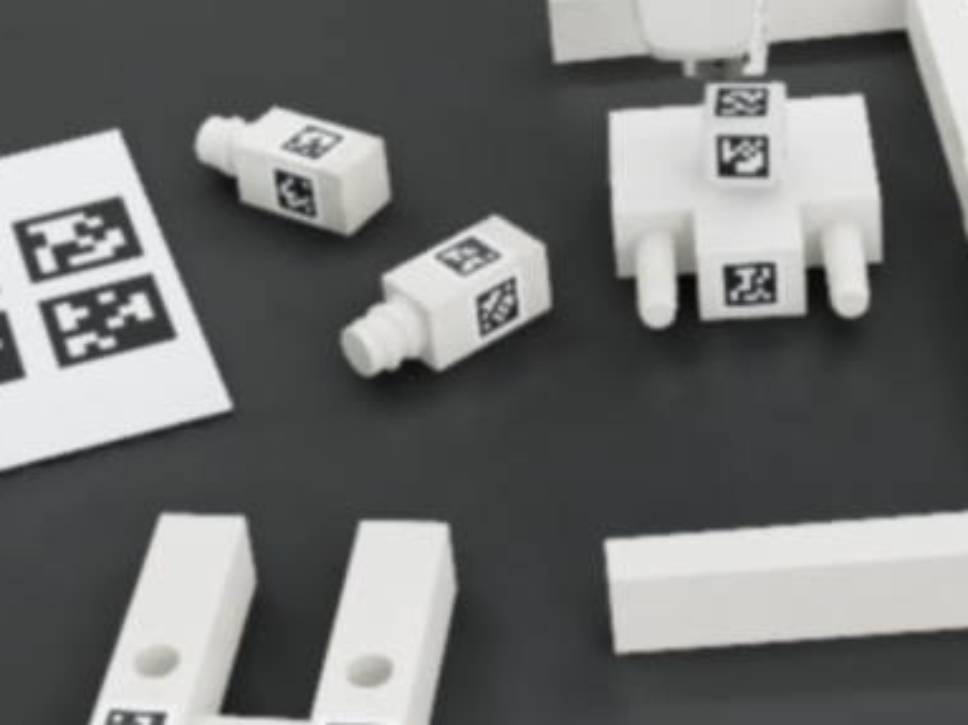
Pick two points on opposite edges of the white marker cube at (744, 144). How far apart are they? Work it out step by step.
Actual size ≈ 4.1 cm
Edge pixels: (744, 83), (744, 188)
Apparent size = 188 − 83 = 105 px
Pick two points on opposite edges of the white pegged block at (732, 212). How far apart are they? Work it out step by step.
Actual size ≈ 10.0 cm
Edge pixels: (612, 219), (879, 205)
Apparent size = √((879 − 612)² + (219 − 205)²) = 267 px
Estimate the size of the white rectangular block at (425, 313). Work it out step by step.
Actual size ≈ 8.7 cm
Edge pixels: (346, 357), (545, 250)
Apparent size = √((545 − 346)² + (357 − 250)²) = 226 px
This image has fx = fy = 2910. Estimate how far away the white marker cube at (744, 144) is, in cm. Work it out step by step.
Depth = focal length × actual size ÷ apparent size = 2910 × 4.1 ÷ 105 = 113.6 cm
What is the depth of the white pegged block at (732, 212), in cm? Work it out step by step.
Depth = focal length × actual size ÷ apparent size = 2910 × 10.0 ÷ 267 = 109.0 cm
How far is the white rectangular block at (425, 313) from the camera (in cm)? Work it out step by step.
Depth = focal length × actual size ÷ apparent size = 2910 × 8.7 ÷ 226 = 112.0 cm
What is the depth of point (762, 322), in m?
1.093
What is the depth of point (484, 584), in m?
0.993
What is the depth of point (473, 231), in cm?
111.6
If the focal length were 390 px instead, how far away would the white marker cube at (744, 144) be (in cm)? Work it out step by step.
Depth = focal length × actual size ÷ apparent size = 390 × 4.1 ÷ 105 = 15.2 cm
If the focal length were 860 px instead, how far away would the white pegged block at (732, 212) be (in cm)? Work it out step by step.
Depth = focal length × actual size ÷ apparent size = 860 × 10.0 ÷ 267 = 32.2 cm
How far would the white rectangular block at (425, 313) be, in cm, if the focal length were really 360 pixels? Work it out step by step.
Depth = focal length × actual size ÷ apparent size = 360 × 8.7 ÷ 226 = 13.9 cm
